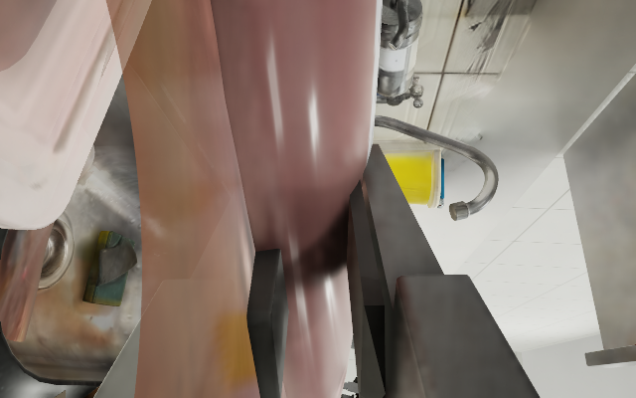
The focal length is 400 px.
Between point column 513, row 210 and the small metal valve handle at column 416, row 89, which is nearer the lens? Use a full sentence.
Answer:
Between the small metal valve handle at column 416, row 89 and point column 513, row 210, the one more in the foreground is the small metal valve handle at column 416, row 89.
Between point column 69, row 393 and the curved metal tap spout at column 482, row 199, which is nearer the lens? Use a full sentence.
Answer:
Between the curved metal tap spout at column 482, row 199 and point column 69, row 393, the one more in the foreground is point column 69, row 393.
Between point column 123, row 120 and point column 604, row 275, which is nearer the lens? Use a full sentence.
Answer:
Between point column 604, row 275 and point column 123, row 120, the one more in the foreground is point column 123, row 120.
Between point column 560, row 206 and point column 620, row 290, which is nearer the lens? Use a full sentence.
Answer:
Between point column 620, row 290 and point column 560, row 206, the one more in the foreground is point column 620, row 290.
